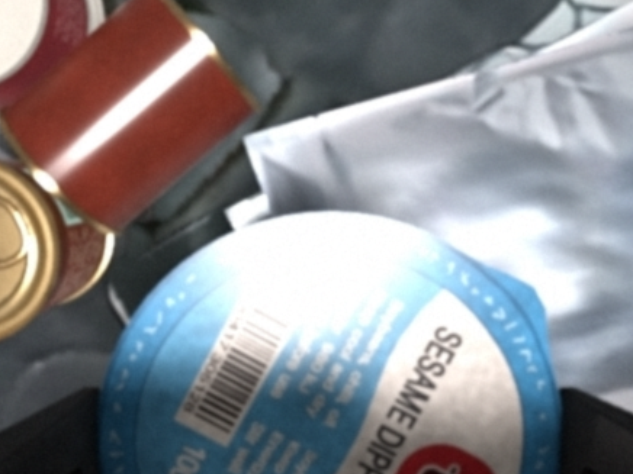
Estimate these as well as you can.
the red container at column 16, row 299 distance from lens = 20.7 cm.
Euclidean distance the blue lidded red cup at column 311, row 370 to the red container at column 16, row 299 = 11.6 cm.
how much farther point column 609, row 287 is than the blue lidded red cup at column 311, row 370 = 10.8 cm.
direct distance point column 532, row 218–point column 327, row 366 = 12.9 cm.
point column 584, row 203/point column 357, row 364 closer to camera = Point column 357, row 364.
